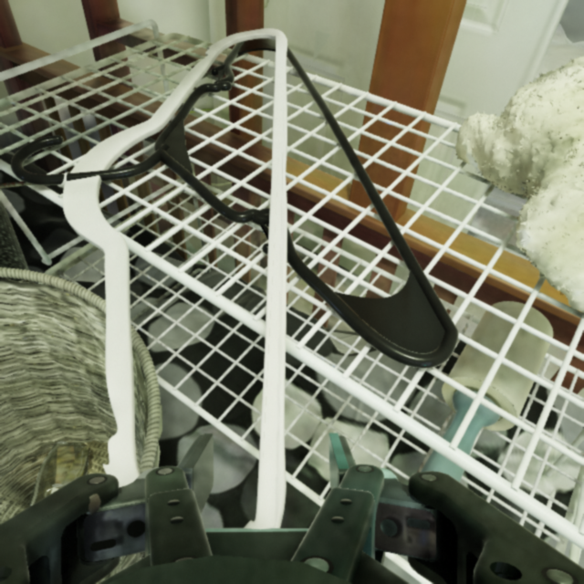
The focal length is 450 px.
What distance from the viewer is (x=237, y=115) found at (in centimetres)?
77.0

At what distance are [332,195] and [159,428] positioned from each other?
0.605 ft

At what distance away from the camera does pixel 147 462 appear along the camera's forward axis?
260 millimetres

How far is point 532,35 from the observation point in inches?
42.44

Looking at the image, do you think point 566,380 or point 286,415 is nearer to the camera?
point 286,415

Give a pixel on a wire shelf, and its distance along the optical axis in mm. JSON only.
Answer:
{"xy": [424, 436], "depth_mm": 194}

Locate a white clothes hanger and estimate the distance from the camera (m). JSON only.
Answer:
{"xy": [110, 241], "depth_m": 0.253}

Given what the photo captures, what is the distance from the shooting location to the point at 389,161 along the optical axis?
580mm

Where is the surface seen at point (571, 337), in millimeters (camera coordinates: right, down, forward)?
(356, 57, 574)

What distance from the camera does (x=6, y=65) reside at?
1.05 metres

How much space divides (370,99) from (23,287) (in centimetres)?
31.7

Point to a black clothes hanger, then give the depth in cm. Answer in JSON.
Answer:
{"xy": [388, 328], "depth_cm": 21.9}

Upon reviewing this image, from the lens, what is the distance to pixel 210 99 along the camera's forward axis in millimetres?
1791

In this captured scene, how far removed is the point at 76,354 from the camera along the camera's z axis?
0.39 metres

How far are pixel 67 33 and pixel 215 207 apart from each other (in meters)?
1.29

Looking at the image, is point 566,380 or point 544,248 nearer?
point 544,248

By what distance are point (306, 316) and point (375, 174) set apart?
0.698 ft

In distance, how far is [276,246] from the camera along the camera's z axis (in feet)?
0.81

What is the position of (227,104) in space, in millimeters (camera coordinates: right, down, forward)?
(-53, -154, 372)

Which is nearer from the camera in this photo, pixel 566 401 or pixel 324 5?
pixel 566 401
